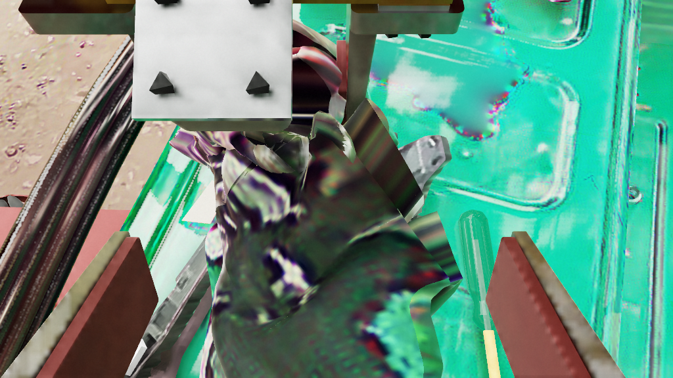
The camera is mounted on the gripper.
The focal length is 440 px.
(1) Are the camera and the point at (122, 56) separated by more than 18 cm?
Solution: Yes.
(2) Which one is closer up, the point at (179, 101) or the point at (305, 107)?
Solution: point at (179, 101)
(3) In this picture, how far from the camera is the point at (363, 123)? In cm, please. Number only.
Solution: 12.6
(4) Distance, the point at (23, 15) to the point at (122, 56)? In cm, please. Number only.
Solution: 29.6
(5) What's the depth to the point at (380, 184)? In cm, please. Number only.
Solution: 12.5
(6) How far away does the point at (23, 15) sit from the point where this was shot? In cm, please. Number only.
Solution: 9.9
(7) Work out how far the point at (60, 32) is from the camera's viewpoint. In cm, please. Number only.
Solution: 10.3
